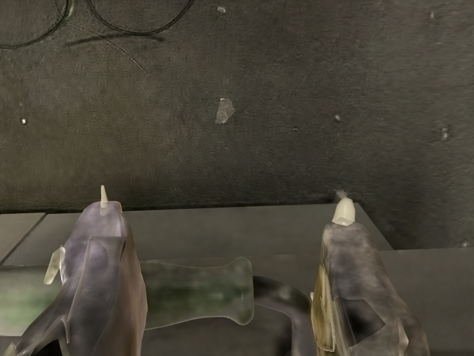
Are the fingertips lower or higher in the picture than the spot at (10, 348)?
Higher

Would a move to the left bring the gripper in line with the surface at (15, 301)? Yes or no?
Yes

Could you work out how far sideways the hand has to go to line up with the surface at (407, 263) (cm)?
Right by 7.4cm

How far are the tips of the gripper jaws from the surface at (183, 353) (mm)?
71mm

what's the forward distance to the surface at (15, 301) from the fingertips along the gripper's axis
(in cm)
1.7cm

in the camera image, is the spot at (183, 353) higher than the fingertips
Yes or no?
No

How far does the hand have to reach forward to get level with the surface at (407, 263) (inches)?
3.0in

